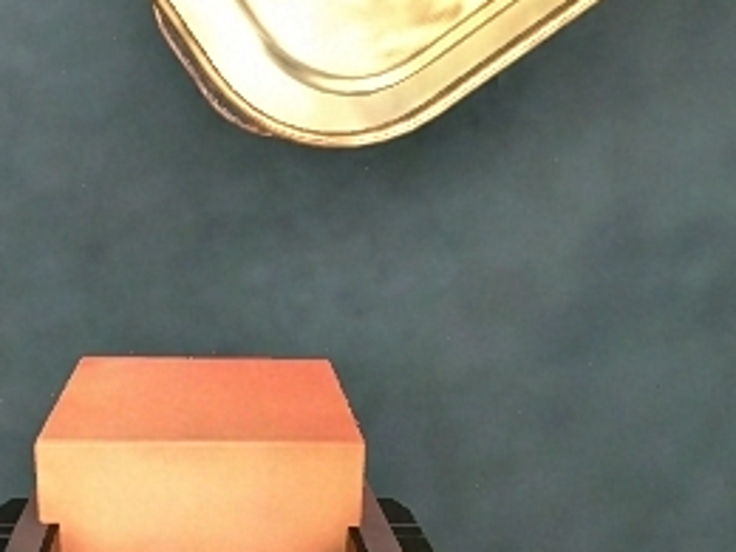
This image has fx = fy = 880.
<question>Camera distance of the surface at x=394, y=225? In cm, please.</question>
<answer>20.0 cm</answer>
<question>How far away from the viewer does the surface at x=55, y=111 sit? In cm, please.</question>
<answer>18.2 cm</answer>
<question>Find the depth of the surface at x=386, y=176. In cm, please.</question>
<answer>19.8 cm</answer>
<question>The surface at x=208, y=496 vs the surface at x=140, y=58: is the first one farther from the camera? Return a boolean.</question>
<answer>False</answer>
